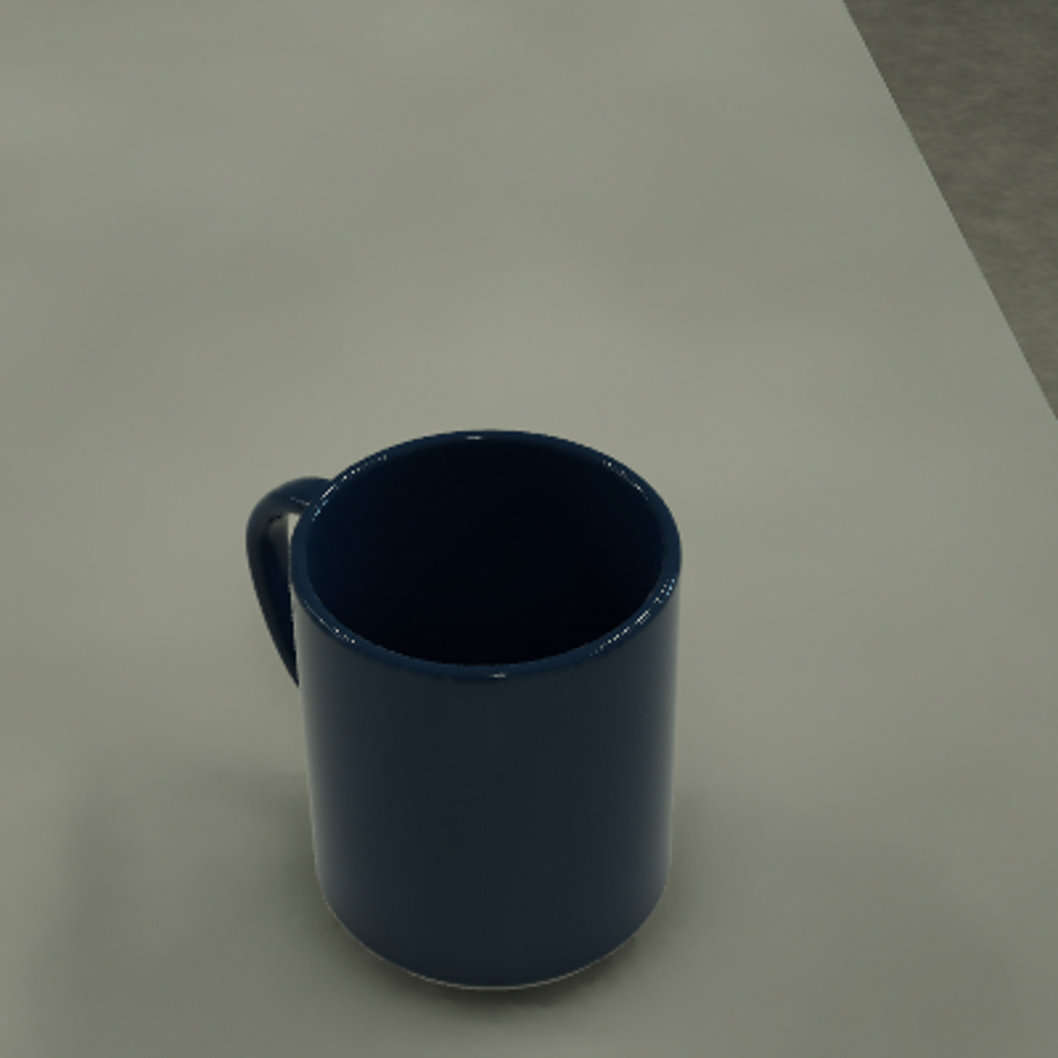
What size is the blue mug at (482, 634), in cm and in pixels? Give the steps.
Physical size ~ 11.9 cm
Opposite edges: (437, 433), (559, 978)
Size in the image = sqrt((559 - 437)**2 + (978 - 433)**2) = 558 px
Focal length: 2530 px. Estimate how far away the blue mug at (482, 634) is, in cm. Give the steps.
Depth = focal length * physical size / size in the image = 2530 * 11.9 / 558 = 54.0 cm
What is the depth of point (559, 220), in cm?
78.7
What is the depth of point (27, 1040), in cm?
54.2
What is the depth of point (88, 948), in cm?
56.2
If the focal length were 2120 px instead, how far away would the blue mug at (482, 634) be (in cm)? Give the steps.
Depth = focal length * physical size / size in the image = 2120 * 11.9 / 558 = 45.2 cm
